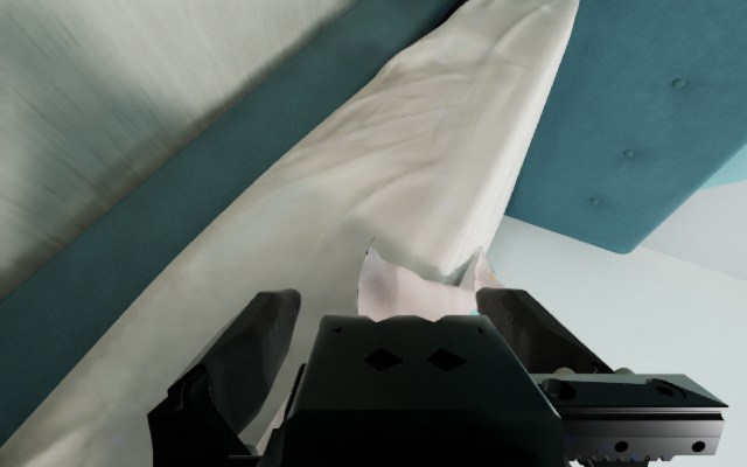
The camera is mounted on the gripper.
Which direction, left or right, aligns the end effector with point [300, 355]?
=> Left
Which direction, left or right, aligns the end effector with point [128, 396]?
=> Left
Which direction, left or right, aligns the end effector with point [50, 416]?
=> Left
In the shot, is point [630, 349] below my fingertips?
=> Yes
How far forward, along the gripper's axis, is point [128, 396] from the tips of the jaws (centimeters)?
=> 9.4 cm
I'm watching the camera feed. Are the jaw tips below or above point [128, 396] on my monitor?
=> Above
